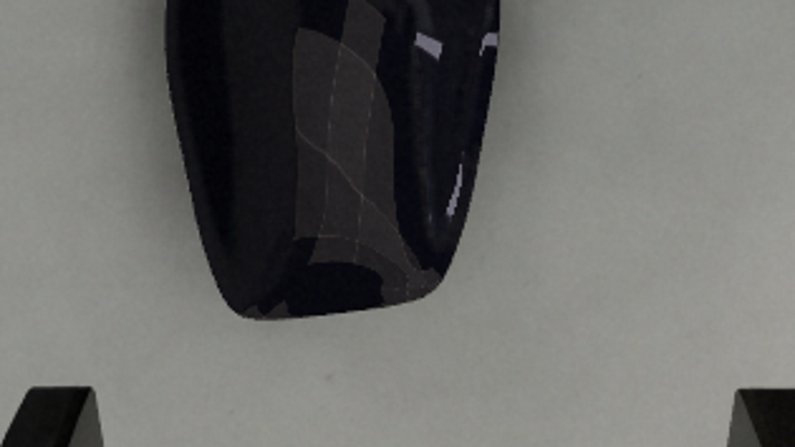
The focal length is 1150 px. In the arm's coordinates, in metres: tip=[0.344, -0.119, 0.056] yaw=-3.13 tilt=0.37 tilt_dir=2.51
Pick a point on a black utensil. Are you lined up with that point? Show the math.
Black utensil: pixel (349, 13)
Spot straight below the gripper: (285, 66)
Error right in the picture ~ 0.012 m
Error up in the picture ~ 0.008 m
Picture right, in the arm's axes = (cos(yaw), sin(yaw)) = (cos(-3.13), sin(-3.13)) = (-1.000, -0.012)
Picture up, in the arm's axes = (-sin(yaw), cos(yaw)) = (0.012, -1.000)
Move = error right * picture right + error up * picture up = 0.012 * (-1.000, -0.012) + 0.008 * (0.012, -1.000) = (-0.012, -0.008) m
New position = tip + move = (0.344, -0.119) + (-0.012, -0.008) = (0.332, -0.127) m
Length of the move = sqrt((-0.012)**2 + (-0.008)**2) = 0.014 m
Lined up (within 0.02 m)? 0.014 < 0.02, so yes
